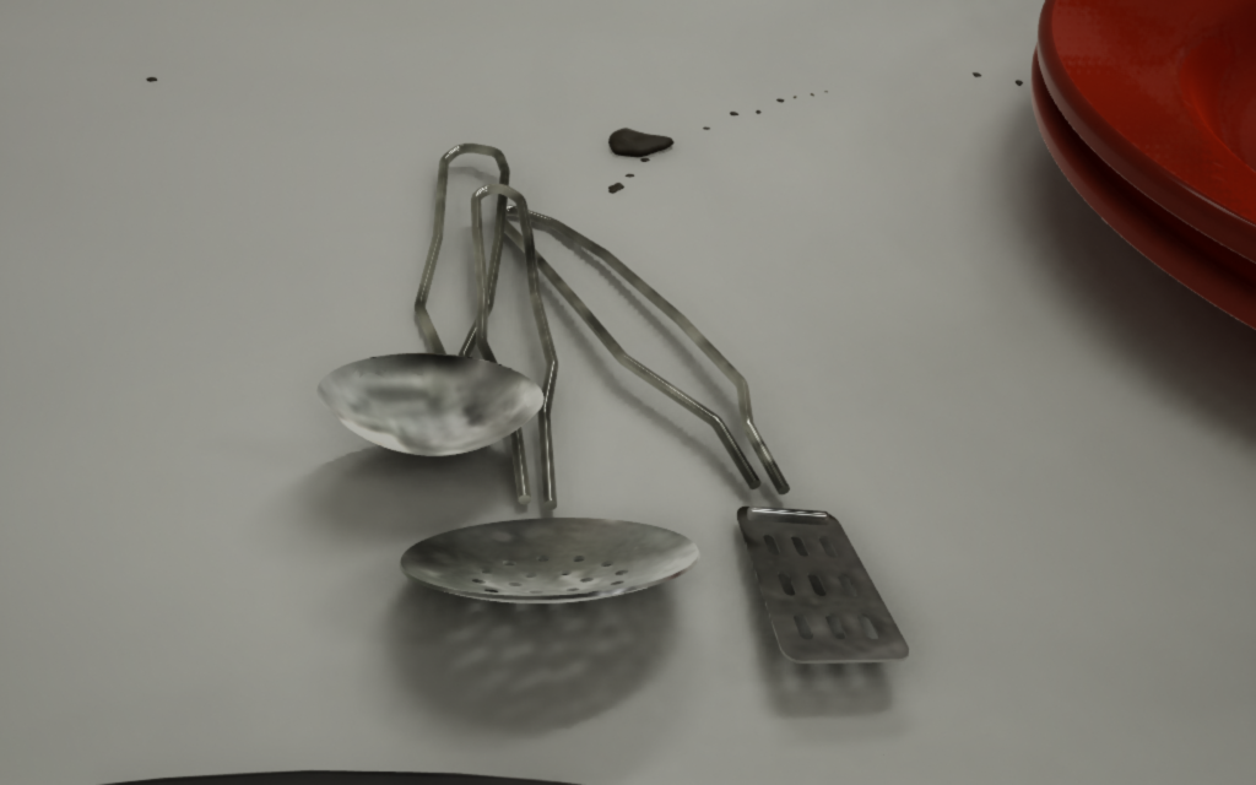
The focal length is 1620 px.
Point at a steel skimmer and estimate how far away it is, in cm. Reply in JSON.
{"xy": [528, 545], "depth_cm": 26.7}
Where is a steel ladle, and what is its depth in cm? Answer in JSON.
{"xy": [497, 405], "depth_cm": 26.8}
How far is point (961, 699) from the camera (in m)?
0.245
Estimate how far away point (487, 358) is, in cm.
30.8
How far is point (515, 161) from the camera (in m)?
0.385
